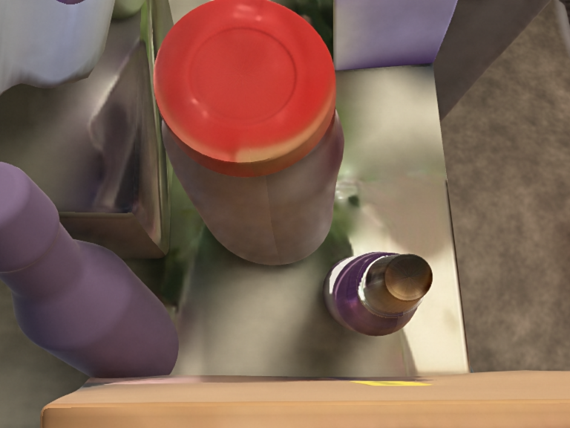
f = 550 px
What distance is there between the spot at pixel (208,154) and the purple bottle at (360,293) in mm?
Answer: About 163 mm.
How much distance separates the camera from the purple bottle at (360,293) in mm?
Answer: About 399 mm.
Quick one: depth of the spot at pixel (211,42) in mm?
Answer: About 332 mm.
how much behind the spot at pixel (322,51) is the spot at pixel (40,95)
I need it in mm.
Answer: About 59 mm.
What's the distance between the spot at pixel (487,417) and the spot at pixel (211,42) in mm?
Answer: About 255 mm.
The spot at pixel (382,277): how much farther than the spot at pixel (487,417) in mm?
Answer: About 174 mm.
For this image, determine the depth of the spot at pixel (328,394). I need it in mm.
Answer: About 215 mm.
